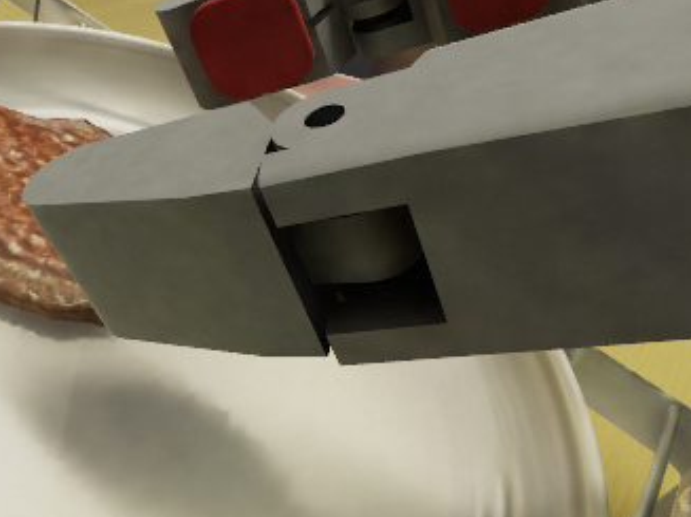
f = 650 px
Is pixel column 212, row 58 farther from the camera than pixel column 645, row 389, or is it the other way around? Pixel column 645, row 389
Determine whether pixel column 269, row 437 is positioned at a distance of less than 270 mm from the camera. Yes
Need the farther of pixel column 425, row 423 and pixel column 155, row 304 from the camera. Pixel column 425, row 423
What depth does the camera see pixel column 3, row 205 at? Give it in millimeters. 156 mm
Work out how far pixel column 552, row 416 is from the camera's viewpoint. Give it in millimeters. 164 mm
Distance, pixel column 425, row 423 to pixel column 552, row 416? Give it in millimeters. 29 mm
